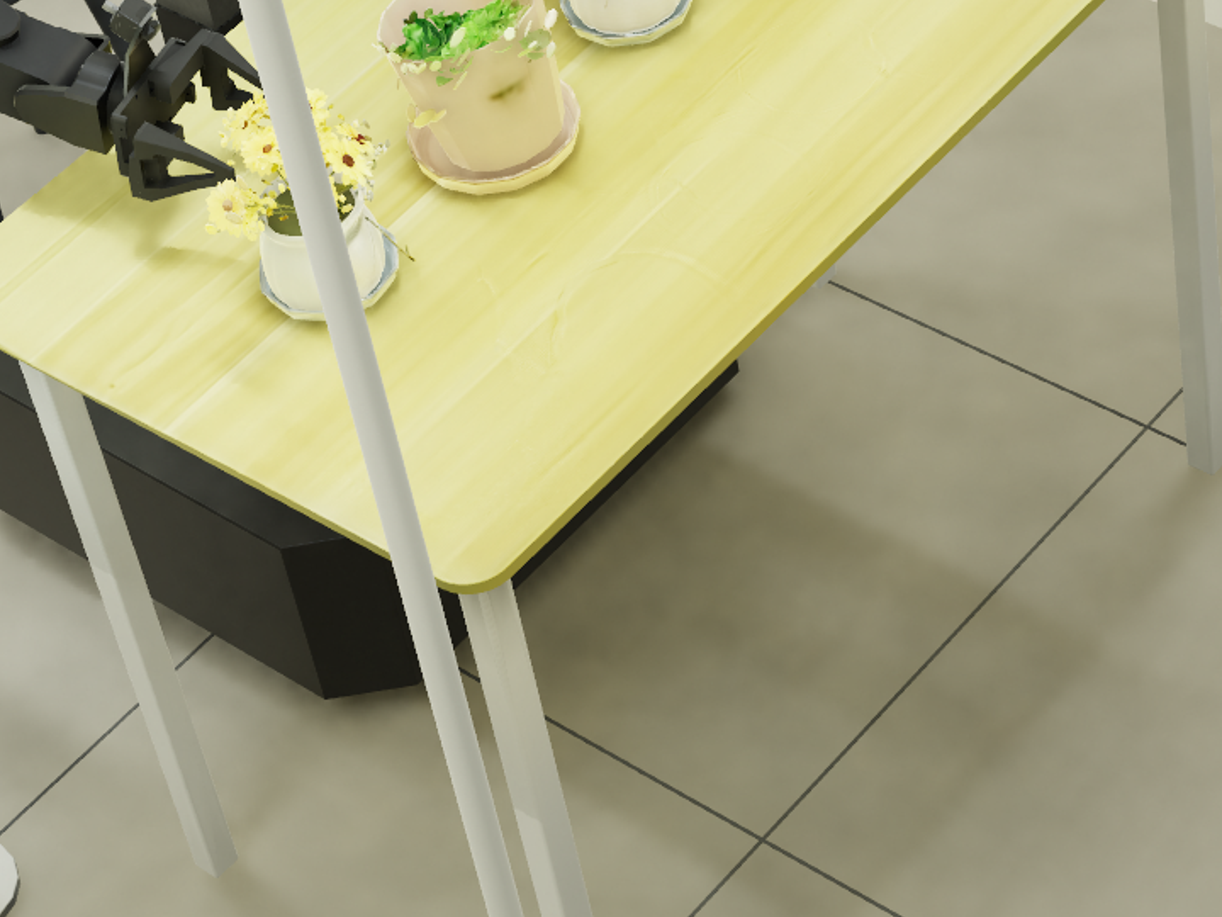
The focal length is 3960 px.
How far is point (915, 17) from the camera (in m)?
3.152
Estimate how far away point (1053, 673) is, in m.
3.608
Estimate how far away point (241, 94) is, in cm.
310.5
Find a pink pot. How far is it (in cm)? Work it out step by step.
Location: (482, 84)
Opposite edges: (412, 98), (550, 32)
Size in the image = √((550 − 412)² + (98 − 32)²) = 153 px
True size ≈ 12.1 cm
Distance = focal length × true size ÷ size in the image = 3960 × 12.1 ÷ 153 = 313.2 cm
